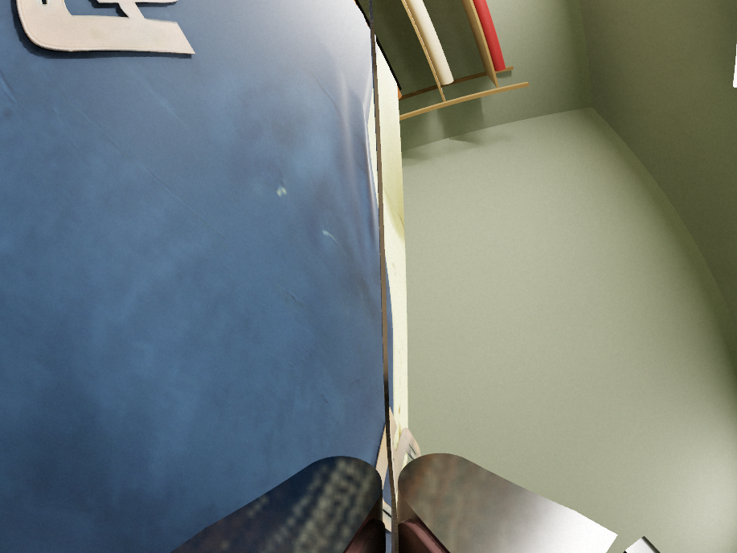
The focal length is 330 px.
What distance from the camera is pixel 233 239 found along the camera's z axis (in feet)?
0.497

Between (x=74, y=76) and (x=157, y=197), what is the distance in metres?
0.066

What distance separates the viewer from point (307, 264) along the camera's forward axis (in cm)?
21.1

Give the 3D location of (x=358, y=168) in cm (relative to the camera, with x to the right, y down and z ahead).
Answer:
(-1.0, -11.5, 33.3)

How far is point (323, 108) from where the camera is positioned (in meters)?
0.282

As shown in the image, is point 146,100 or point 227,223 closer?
point 146,100

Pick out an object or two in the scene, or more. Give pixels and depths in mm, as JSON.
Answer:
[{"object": "pale interlocked template", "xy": [137, 27], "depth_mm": 95}]

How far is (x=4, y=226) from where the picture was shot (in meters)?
0.052

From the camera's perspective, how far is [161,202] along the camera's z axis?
11.4 centimetres

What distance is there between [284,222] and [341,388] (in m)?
0.119

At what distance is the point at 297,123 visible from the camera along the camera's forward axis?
0.764ft

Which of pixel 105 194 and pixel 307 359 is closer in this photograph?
pixel 105 194

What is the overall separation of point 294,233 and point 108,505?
0.584 ft

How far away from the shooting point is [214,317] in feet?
0.430

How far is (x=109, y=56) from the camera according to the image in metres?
0.086

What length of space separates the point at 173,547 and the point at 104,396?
6.3 centimetres

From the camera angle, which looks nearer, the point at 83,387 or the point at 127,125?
the point at 83,387

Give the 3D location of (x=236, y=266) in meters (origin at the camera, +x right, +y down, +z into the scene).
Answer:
(-0.064, -0.005, 0.151)
